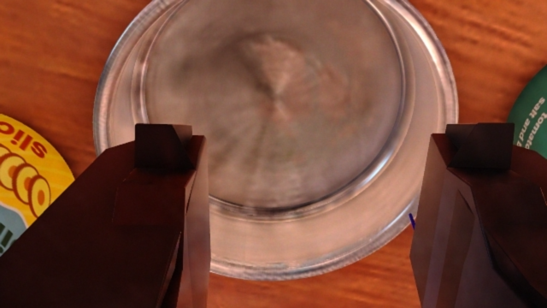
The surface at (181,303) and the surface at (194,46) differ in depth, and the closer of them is the surface at (181,303).
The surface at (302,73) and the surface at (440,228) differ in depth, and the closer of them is the surface at (440,228).
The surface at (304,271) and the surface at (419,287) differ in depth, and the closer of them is the surface at (419,287).
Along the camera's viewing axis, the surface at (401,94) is 173 mm out.
